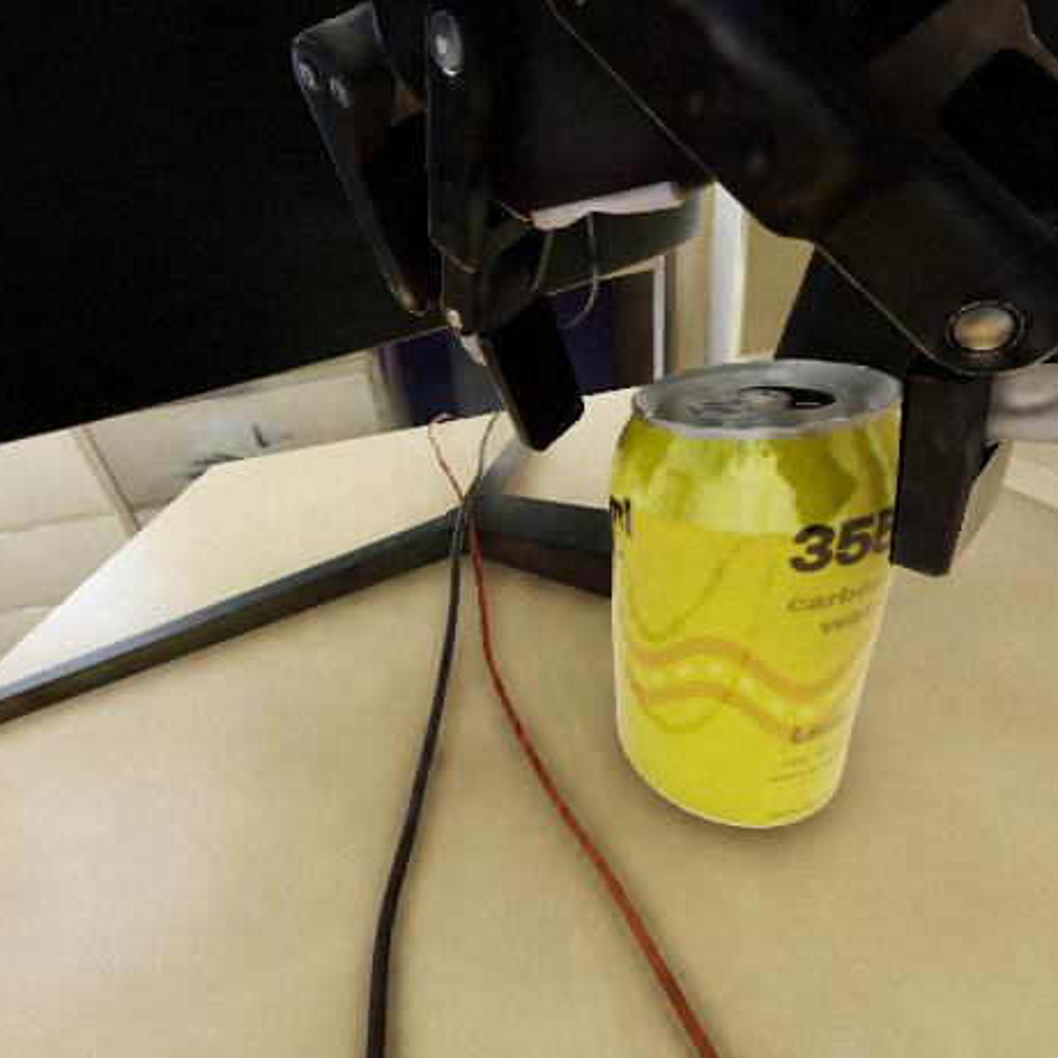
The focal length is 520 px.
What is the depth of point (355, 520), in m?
0.39
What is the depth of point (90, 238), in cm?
21.6
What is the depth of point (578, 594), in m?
0.27
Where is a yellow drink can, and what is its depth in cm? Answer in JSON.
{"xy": [744, 472], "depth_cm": 10.1}
